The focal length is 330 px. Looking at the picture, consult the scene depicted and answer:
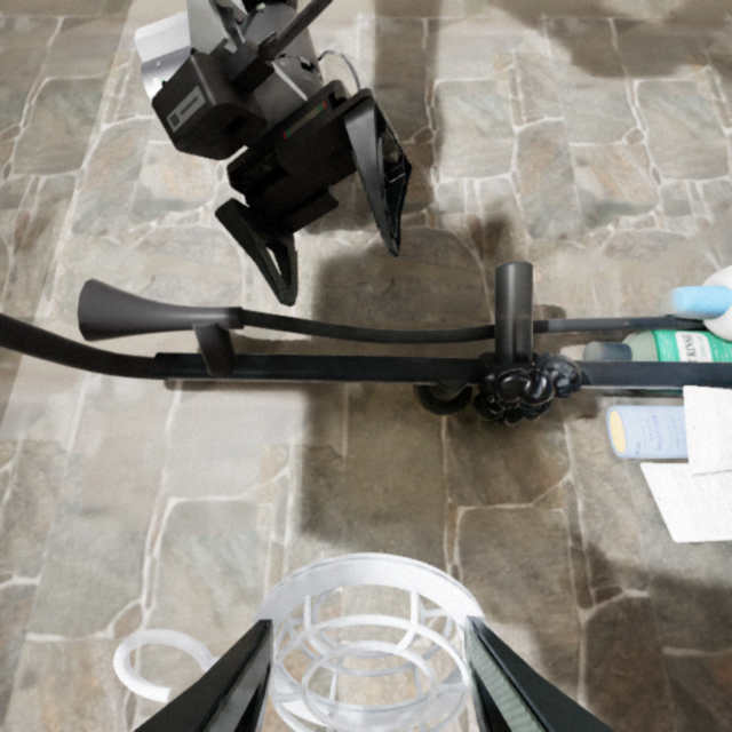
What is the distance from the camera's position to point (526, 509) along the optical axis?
0.339 m

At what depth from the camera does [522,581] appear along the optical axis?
1.055 ft

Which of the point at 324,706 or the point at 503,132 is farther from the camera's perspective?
the point at 503,132

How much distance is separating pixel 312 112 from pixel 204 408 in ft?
0.989

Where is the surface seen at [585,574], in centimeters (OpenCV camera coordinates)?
(21.6, 20.6, 32.3)

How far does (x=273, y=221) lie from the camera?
0.269 m

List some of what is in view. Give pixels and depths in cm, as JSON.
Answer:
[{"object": "pale blue bottle", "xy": [629, 428], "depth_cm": 33.3}]

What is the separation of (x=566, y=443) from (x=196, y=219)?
1.741 ft

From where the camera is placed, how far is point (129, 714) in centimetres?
29.6

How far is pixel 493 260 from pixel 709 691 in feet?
1.542

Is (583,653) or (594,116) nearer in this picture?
(583,653)

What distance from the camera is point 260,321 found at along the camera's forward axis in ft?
0.952

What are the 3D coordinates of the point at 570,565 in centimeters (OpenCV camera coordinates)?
(20.3, 19.8, 32.5)

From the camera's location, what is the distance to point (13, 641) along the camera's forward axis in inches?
12.26

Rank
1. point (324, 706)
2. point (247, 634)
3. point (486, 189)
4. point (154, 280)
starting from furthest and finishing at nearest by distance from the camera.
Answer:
point (486, 189) → point (154, 280) → point (324, 706) → point (247, 634)

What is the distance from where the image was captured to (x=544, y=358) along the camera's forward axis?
29.6cm

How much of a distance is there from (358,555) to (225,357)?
0.797ft

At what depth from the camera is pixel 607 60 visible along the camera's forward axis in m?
0.508
